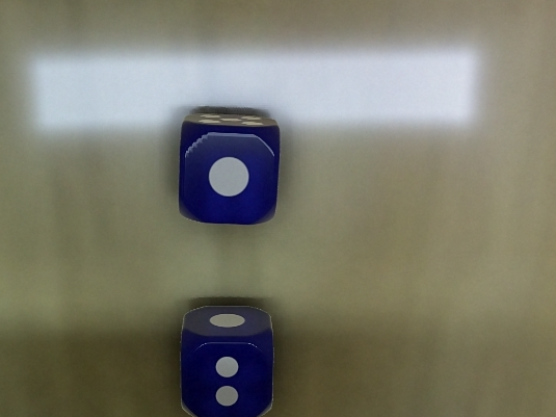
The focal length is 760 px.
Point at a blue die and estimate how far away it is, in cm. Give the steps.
Pixel: (247, 179)
Edges: (178, 167), (279, 171)
Apparent size = sqrt((279 - 178)^2 + (171 - 167)^2) = 101 px
Physical size ≈ 1.2 cm
Distance from the camera = focal length * physical size / apparent size = 760 * 1.2 / 101 = 9.0 cm
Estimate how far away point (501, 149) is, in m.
0.10
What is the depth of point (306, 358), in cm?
11.2
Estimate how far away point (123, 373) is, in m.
0.11
